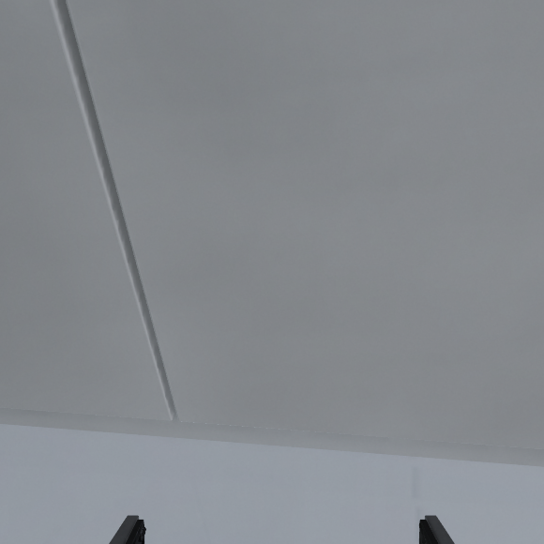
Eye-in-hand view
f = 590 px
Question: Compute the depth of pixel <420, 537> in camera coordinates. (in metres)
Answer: 0.199 m

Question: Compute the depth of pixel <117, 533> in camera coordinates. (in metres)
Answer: 0.192 m

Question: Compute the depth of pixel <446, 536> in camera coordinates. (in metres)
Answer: 0.189 m

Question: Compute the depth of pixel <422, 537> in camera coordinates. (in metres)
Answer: 0.195 m

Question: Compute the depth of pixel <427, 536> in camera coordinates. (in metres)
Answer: 0.191 m

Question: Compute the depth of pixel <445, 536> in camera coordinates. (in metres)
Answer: 0.189 m

